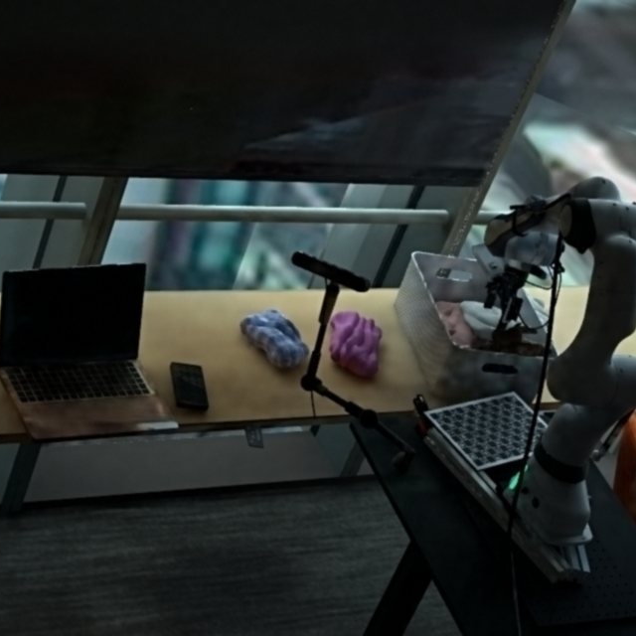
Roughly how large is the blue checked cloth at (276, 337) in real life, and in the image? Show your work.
Real size ≈ 16.5 cm
Edges: (252, 314), (300, 361)
Size in the image = √((300 − 252)² + (361 − 314)²) = 67 px
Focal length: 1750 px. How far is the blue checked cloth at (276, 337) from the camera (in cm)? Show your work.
Depth = focal length × real size ÷ size in the image = 1750 × 16.5 ÷ 67 = 431.0 cm
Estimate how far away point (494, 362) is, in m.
4.11
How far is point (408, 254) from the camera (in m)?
4.66
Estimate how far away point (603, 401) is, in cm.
361.9
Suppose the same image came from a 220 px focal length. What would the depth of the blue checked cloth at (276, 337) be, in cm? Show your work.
Depth = focal length × real size ÷ size in the image = 220 × 16.5 ÷ 67 = 54.2 cm
